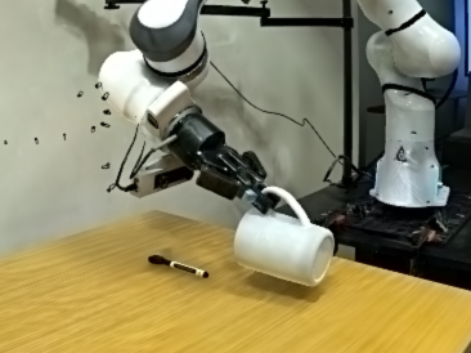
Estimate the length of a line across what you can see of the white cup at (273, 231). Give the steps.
Real size ≈ 13.8 cm
Edges: (240, 220), (333, 251)
Size in the image = √((333 − 240)² + (251 − 220)²) = 98 px
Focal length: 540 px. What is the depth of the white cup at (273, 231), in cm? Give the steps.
Distance from the camera = focal length × real size ÷ size in the image = 540 × 13.8 ÷ 98 = 76.0 cm
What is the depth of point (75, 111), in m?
1.176
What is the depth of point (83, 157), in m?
1.213
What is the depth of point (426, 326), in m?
0.650
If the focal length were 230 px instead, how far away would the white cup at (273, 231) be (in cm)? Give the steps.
Distance from the camera = focal length × real size ÷ size in the image = 230 × 13.8 ÷ 98 = 32.4 cm
